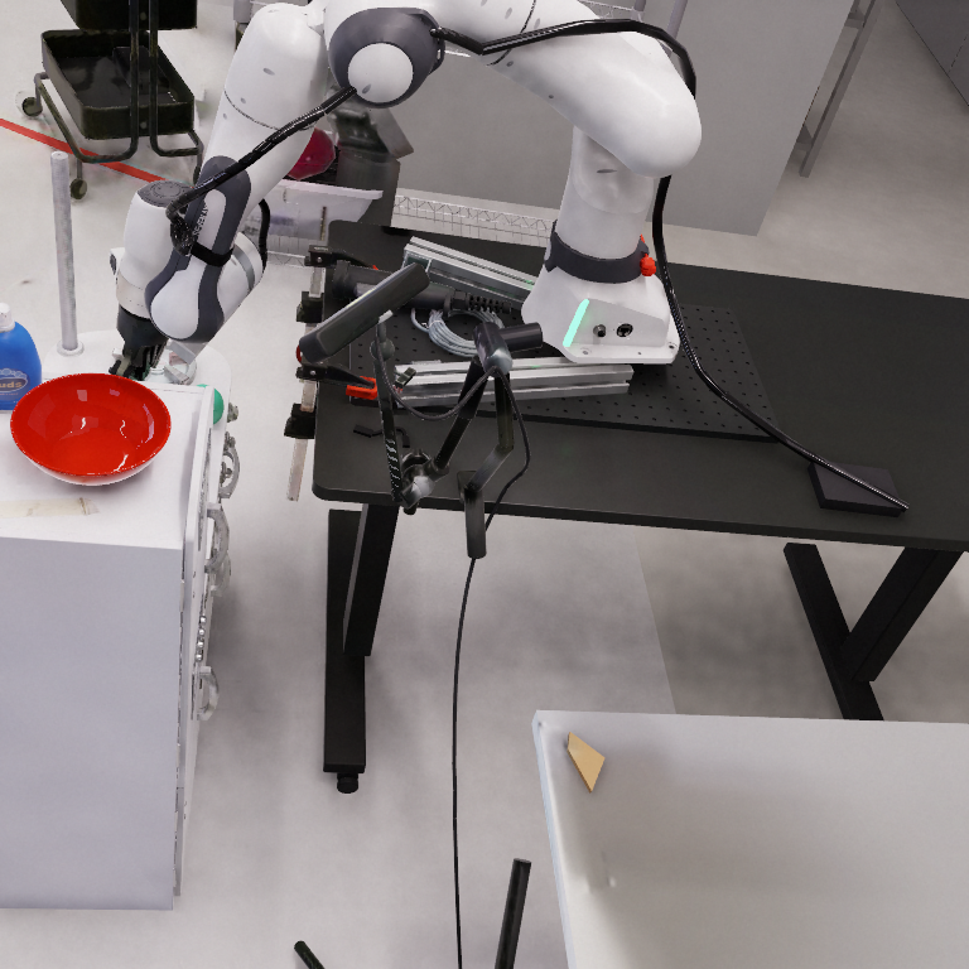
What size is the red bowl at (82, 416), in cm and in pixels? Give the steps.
Actual size ≈ 16.0 cm
Opposite edges: (10, 428), (171, 428)
Apparent size = 171 - 10 = 161 px
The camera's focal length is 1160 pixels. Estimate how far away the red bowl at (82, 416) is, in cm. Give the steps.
Distance = focal length · actual size / apparent size = 1160 · 16.0 / 161 = 115.3 cm
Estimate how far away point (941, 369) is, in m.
1.84
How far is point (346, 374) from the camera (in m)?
1.49
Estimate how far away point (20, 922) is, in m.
1.68
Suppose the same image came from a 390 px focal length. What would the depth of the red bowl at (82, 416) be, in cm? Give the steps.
Distance = focal length · actual size / apparent size = 390 · 16.0 / 161 = 38.8 cm
